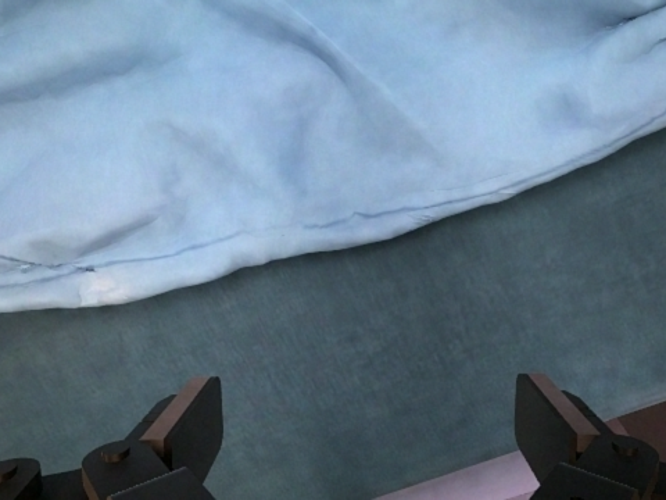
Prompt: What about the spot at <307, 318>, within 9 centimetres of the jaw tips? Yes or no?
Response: No.

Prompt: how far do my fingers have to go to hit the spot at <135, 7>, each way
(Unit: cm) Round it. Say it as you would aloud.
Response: Eleven centimetres to the left, fourteen centimetres up, eleven centimetres forward.

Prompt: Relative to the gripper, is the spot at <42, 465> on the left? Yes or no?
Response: Yes.

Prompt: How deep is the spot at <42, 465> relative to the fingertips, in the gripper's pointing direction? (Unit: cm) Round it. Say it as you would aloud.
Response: Fifteen centimetres.

